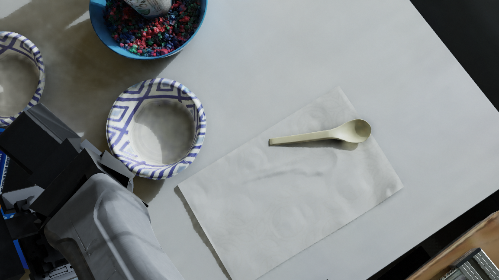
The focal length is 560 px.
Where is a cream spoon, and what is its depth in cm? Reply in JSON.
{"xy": [359, 132], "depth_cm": 81.8}
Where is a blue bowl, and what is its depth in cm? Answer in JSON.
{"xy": [96, 23], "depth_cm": 82.1}
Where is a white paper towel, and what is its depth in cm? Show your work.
Position in the image: (233, 204)
Edge pixels: (207, 237), (372, 136)
Size in the image = sqrt((372 - 207)**2 + (237 - 136)**2) = 193 px
True size ~ 28.2 cm
Depth = focal length * true size / size in the image = 560 * 28.2 / 193 = 81.8 cm
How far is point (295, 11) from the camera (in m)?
0.86
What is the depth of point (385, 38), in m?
0.84
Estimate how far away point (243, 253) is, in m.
0.80
